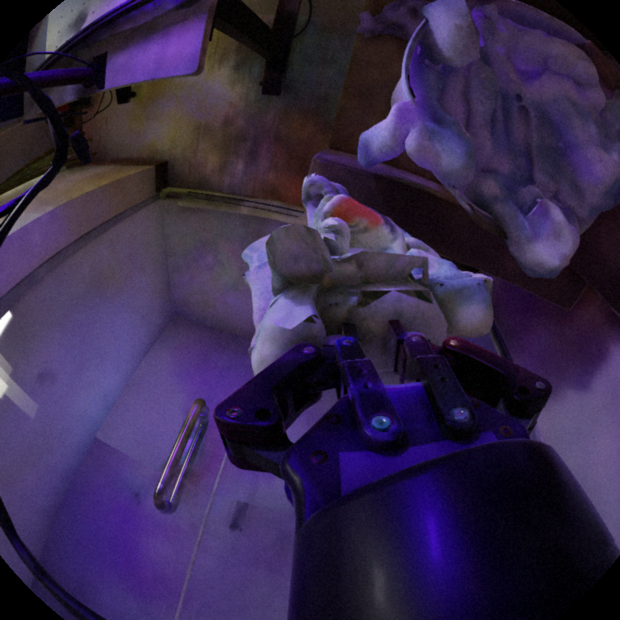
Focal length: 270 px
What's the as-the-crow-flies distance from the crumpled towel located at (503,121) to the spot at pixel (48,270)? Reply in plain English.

That's roughly 1192mm.

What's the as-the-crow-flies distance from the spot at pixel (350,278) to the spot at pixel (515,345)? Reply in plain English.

That's roughly 885mm.

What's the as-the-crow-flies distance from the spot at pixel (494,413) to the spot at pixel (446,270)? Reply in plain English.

That's roughly 141mm.

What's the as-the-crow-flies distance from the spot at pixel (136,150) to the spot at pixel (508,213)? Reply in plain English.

That's roughly 1525mm.

